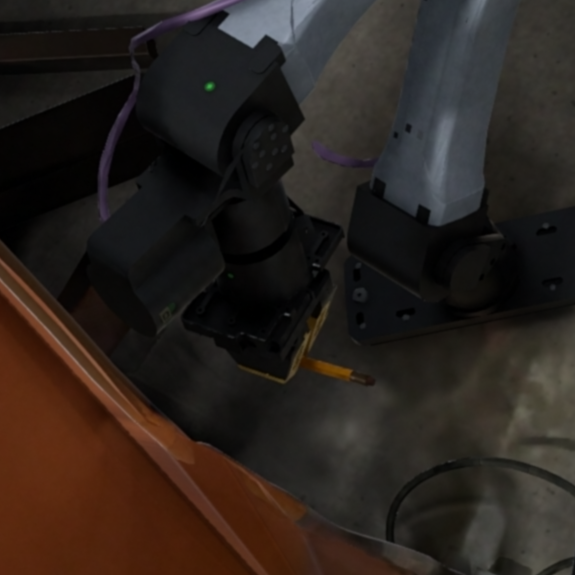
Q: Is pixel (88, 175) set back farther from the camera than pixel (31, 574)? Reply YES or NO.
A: YES
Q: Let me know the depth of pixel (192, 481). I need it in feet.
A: Roughly 4.4 feet from the viewpoint.
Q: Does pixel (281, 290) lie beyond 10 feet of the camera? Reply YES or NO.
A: NO
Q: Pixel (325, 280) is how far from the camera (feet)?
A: Roughly 4.7 feet.
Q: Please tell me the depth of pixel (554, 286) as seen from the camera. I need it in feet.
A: Maybe 5.3 feet.
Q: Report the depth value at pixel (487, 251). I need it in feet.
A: 5.1 feet, roughly.
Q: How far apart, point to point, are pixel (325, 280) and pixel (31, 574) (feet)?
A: Approximately 0.9 feet.
